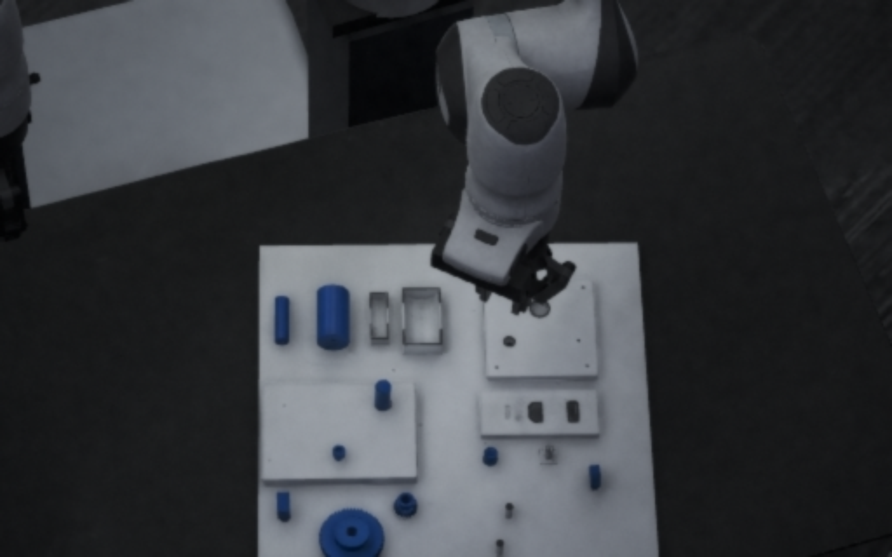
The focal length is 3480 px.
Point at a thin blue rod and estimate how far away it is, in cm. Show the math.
Position in the image: (279, 328)
Edge pixels: (282, 295), (282, 344)
Apparent span = 344 - 295 = 49 px
Physical span ≈ 5.1 cm
Distance = focal length * physical span / apparent span = 3480 * 5.1 / 49 = 362.2 cm
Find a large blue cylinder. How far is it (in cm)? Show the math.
Position in the image: (328, 326)
Edge pixels: (333, 284), (333, 349)
Apparent span = 349 - 284 = 65 px
Physical span ≈ 6.6 cm
Distance = focal length * physical span / apparent span = 3480 * 6.6 / 65 = 353.4 cm
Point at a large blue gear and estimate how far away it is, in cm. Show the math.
Position in the image: (358, 536)
Edge pixels: (319, 532), (382, 532)
Apparent span = 382 - 319 = 63 px
Physical span ≈ 6.1 cm
Distance = focal length * physical span / apparent span = 3480 * 6.1 / 63 = 337.0 cm
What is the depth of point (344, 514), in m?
3.37
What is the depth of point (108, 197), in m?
3.56
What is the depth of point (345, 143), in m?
3.60
